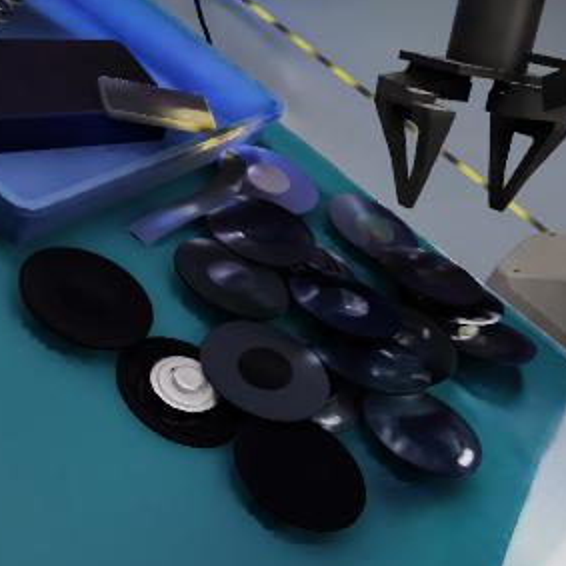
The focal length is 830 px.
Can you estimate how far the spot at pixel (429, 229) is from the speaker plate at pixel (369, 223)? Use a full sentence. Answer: The spot at pixel (429, 229) lies at a distance from the speaker plate at pixel (369, 223) of about 1420 mm.
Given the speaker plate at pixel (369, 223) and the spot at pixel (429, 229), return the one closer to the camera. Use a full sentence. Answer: Comparing the speaker plate at pixel (369, 223) with the spot at pixel (429, 229), the nearer to the camera is the speaker plate at pixel (369, 223).
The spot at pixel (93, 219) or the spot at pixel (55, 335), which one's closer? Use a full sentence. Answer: Comparing the spot at pixel (55, 335) with the spot at pixel (93, 219), the nearer to the camera is the spot at pixel (55, 335).
